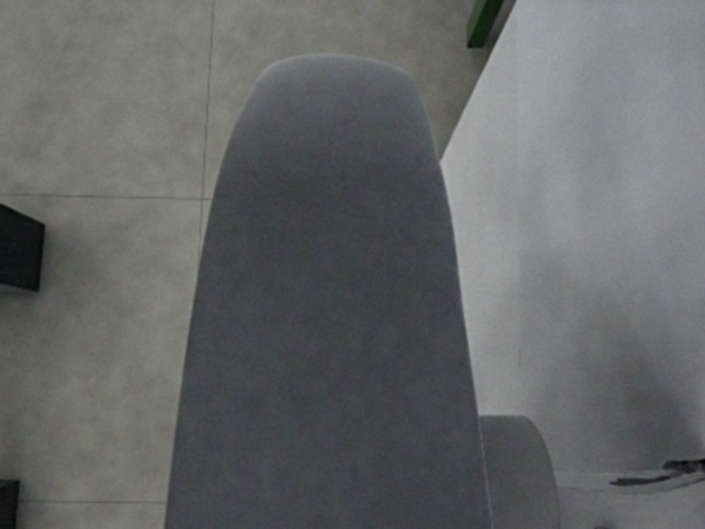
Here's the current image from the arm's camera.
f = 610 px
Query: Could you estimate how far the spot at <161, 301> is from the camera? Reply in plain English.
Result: Maybe 1.23 m.
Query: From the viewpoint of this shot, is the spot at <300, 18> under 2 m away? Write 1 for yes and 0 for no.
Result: 1
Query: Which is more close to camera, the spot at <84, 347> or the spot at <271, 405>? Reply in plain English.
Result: The closer one is the spot at <271, 405>.
